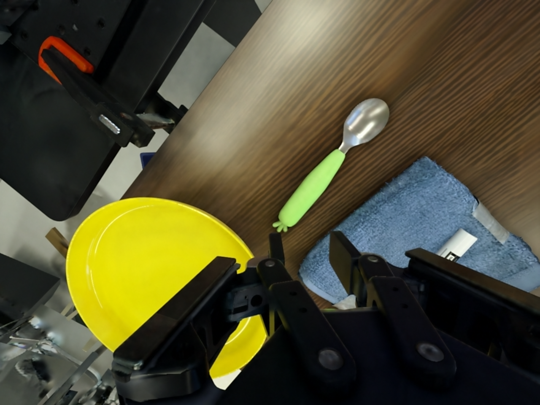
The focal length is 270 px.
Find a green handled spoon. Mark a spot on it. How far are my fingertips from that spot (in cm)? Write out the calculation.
Where the fingertips would meet: at (304, 245), depth: about 16.9 cm
Green handled spoon: at (370, 114), depth: about 23.6 cm
Ahead = object depth - fingertip depth = 23.6 - 16.9 = 6.7 cm
Right of the fingertips: about 6.7 cm
Down from the fingertips: about -10.5 cm
Total distance = sqrt(ahead^2 + right^2 + down^2) = sqrt(6.7^2 + 6.7^2 + (-10.5)^2) = 14.1 cm
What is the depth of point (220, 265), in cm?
11.2
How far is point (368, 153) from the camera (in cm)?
25.2
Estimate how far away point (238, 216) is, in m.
0.293
